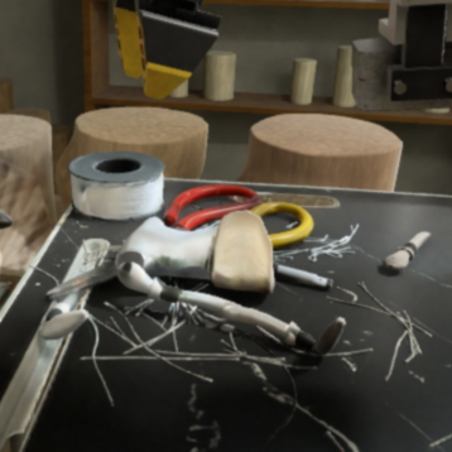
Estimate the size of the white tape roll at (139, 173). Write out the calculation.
Real span ≈ 8.1 cm
Opposite edges: (72, 186), (162, 186)
Apparent span = 162 - 72 = 90 px
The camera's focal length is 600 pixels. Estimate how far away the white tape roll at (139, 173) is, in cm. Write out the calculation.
Depth = focal length × real span / apparent span = 600 × 8.1 / 90 = 54.0 cm
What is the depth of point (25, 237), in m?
1.279
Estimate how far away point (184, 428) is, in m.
0.300
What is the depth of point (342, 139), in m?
1.044
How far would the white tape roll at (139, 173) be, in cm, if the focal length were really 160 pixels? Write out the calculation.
Depth = focal length × real span / apparent span = 160 × 8.1 / 90 = 14.4 cm
